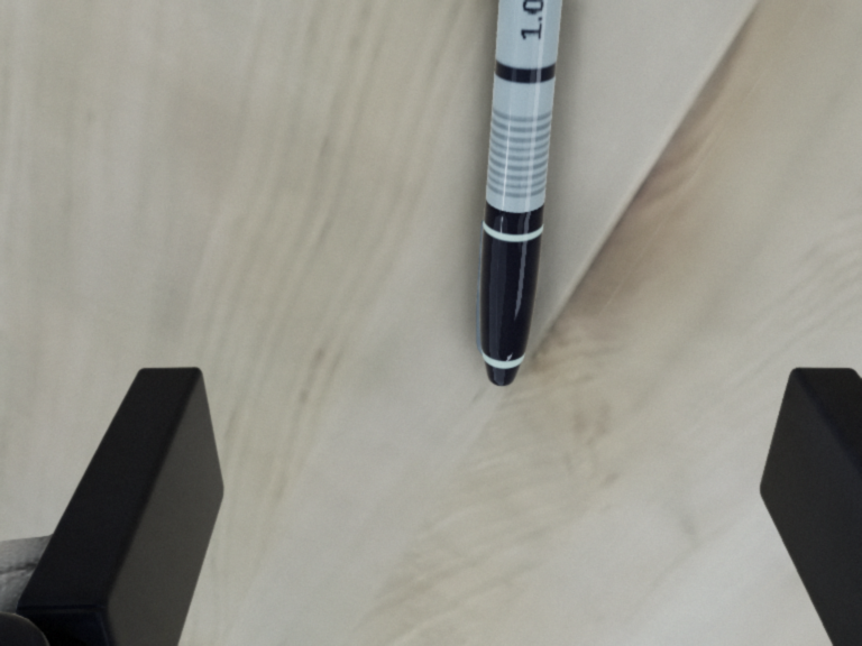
Only counting the approach direction, the pen @ <526, 123> is forward of the fingertip plane by 6.0 centimetres.
Relative to the jaws and in their own frame, the point at <663, 122> is 3.9 centimetres to the right, 1.6 centimetres up and 7.1 centimetres forward.
The remaining forward travel before the fingers are even with the point at <540, 610> is 9.4 centimetres.
The arm brings its fingertips to the point at <676, 550> by translating the gripper 6.8 centimetres to the right, 12.3 centimetres down and 8.6 centimetres forward.
